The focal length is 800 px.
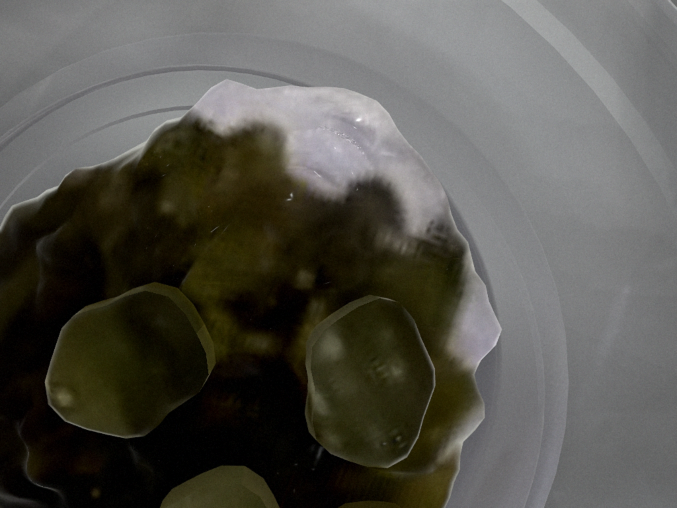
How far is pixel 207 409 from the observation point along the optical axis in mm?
141

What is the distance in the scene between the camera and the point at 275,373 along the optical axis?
14.3 centimetres

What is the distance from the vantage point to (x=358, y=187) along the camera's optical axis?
0.472 ft

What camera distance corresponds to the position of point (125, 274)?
0.14 metres

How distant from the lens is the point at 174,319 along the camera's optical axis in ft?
0.42

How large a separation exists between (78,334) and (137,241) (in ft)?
0.08

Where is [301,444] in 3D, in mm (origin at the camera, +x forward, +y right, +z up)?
(144, -7, -35)

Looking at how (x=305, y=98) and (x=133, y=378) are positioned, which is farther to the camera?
(x=305, y=98)

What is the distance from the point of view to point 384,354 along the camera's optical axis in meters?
0.14

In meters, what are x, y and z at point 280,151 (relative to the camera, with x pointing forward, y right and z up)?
(0.145, -0.011, 0.019)

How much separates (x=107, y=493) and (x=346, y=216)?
0.221 ft

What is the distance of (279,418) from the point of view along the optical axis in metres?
0.14

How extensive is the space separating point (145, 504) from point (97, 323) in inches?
1.57

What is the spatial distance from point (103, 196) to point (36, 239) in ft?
0.05

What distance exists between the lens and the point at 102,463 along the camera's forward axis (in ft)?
0.48
